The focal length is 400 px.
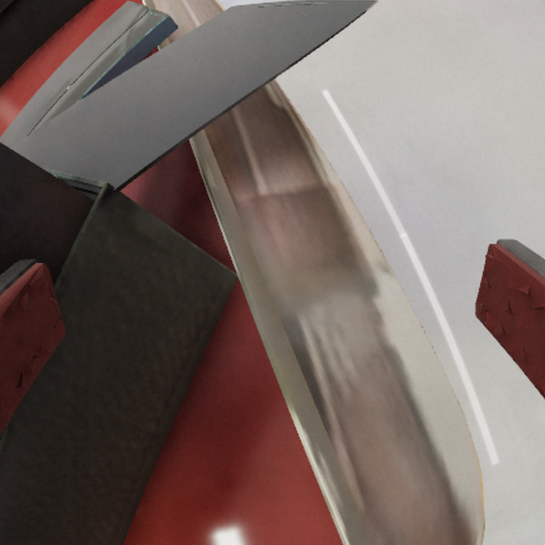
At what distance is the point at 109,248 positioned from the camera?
0.319 feet

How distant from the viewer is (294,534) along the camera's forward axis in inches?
4.41

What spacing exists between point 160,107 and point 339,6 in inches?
4.80

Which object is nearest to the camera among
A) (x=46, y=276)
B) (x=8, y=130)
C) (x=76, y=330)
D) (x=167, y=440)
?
(x=46, y=276)

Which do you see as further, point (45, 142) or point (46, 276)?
point (45, 142)

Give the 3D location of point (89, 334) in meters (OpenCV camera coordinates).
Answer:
(-0.049, 0.016, 0.099)

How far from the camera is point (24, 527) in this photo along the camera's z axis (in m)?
0.088

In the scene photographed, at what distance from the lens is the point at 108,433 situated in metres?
0.113

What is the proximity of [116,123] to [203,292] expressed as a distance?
0.226 feet

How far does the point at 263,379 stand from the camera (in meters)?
0.135

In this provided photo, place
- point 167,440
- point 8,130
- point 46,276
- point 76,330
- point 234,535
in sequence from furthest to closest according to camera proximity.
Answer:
1. point 8,130
2. point 167,440
3. point 234,535
4. point 76,330
5. point 46,276

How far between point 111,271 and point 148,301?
0.018 meters

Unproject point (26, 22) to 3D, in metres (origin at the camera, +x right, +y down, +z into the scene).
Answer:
(-0.285, -0.295, 0.343)

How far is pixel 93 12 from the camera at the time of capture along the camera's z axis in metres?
0.343

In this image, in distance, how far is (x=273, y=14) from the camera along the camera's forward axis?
19.3 centimetres

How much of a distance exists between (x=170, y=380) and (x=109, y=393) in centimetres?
2.8

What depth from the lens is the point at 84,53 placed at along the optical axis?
26.5cm

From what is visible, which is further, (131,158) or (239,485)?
(239,485)

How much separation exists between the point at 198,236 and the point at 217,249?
12 millimetres

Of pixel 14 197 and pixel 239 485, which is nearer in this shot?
pixel 14 197

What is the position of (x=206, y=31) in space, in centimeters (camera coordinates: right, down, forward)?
(-3.8, -13.9, 20.0)

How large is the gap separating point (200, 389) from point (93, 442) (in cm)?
4.6

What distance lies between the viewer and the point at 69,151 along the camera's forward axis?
0.121 m
